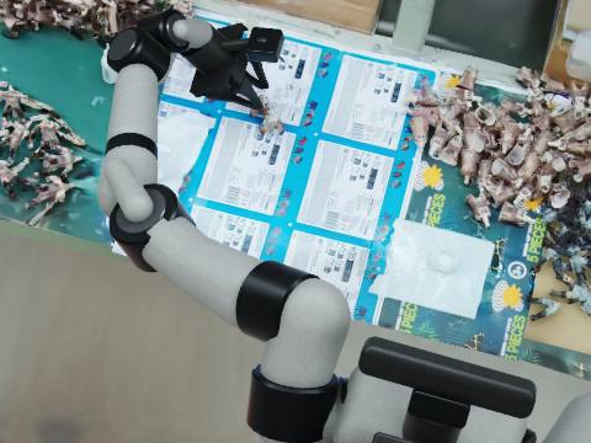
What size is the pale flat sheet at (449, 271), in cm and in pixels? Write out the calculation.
Real size ≈ 12.9 cm
Endpoints: (392, 256), (486, 281)
Size in pixels = √((486 − 392)² + (281 − 256)²) = 97 px
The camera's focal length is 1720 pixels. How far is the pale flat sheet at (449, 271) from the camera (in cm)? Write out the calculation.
Depth = focal length × real size ÷ size in pixels = 1720 × 12.9 ÷ 97 = 228.7 cm
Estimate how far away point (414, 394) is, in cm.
170.6
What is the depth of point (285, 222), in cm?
233.7
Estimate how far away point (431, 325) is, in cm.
227.8
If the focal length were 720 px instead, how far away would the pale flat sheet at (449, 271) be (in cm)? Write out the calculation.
Depth = focal length × real size ÷ size in pixels = 720 × 12.9 ÷ 97 = 95.8 cm
